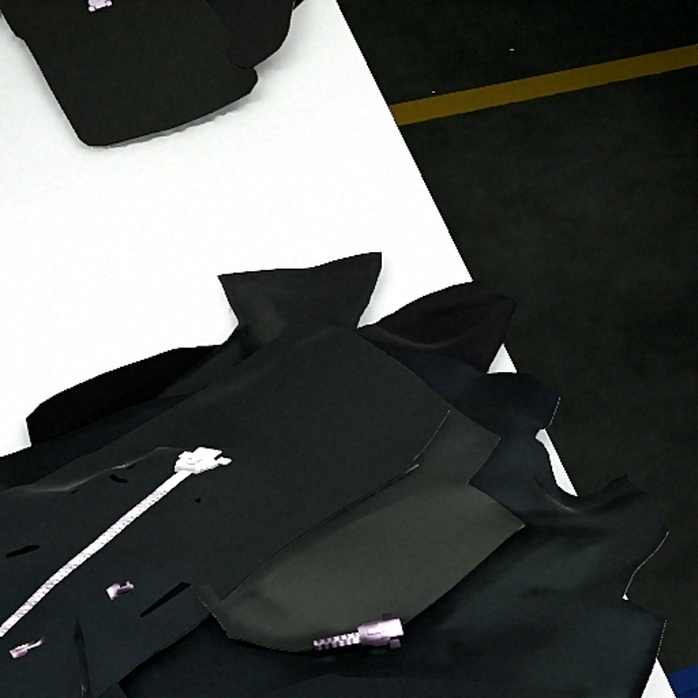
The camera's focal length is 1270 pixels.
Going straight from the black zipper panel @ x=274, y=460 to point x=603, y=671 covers 0.177 metres.
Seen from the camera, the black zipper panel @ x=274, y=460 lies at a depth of 0.587 metres.
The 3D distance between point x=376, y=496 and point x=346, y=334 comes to 0.114 metres.
